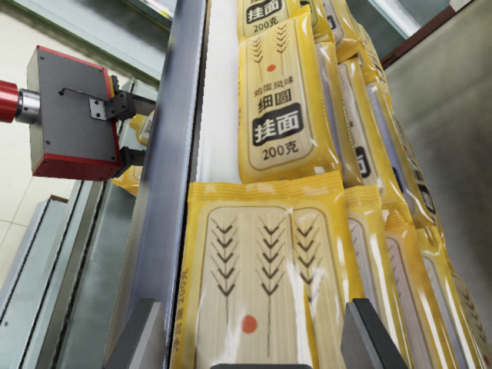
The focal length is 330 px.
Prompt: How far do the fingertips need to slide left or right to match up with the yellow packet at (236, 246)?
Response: left by 0.9 cm

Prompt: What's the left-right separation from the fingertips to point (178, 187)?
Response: left by 5.2 cm

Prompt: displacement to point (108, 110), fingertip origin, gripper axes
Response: left by 17.2 cm, then up by 5.1 cm, then forward by 29.8 cm

